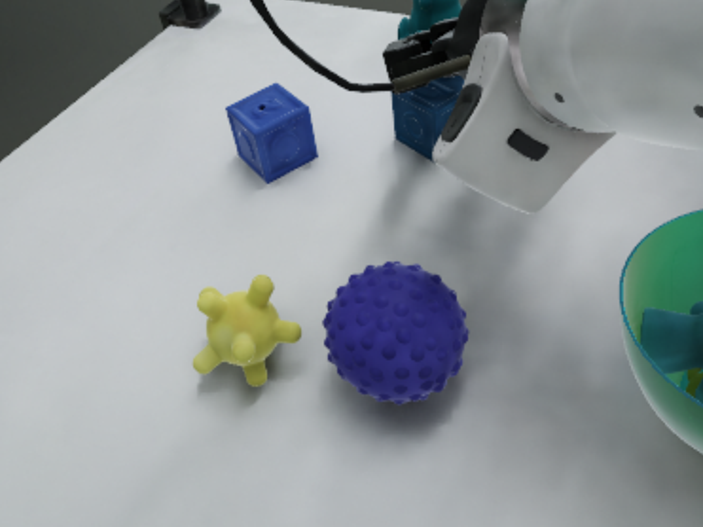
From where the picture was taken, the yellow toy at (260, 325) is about 43.1 centimetres away.
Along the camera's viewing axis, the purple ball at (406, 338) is 37.9 centimetres out.
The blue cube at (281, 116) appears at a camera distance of 57.3 centimetres.
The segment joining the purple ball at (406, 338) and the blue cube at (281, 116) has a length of 26.7 centimetres.
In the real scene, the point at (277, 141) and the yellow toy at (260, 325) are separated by 20.1 centimetres, point to point.
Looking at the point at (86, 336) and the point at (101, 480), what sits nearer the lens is the point at (101, 480).
